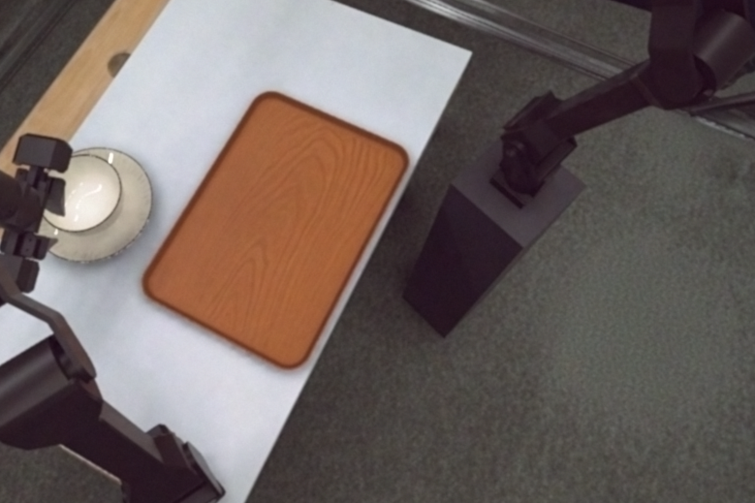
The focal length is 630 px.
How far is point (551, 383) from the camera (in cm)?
145.0
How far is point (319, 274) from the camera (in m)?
0.888
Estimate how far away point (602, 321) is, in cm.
149.6
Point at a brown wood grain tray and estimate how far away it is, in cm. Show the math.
Pixel: (263, 204)
Endpoints: (216, 335), (331, 115)
Size in the image = √((331 − 216)² + (335 − 115)²) = 248 px
Physical size ≈ 37.6 cm
Distance = focal length × physical size / size in the image = 630 × 37.6 / 248 = 95.5 cm
